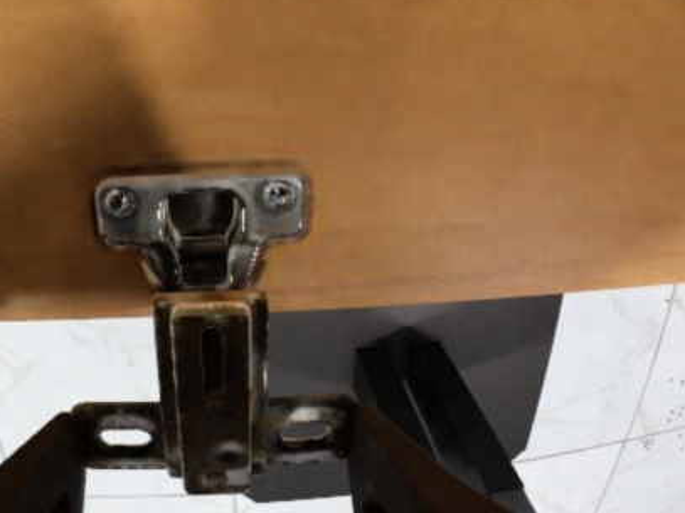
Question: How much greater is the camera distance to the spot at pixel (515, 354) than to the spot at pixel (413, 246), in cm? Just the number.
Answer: 91.4

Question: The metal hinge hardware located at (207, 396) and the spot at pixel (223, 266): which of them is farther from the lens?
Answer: spot at pixel (223, 266)

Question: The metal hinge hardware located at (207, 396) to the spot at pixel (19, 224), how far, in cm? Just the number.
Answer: 5.9

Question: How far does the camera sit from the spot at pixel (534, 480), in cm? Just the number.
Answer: 157.4

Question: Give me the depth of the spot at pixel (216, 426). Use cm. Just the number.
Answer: 9.4

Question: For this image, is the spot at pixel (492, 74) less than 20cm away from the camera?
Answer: Yes.

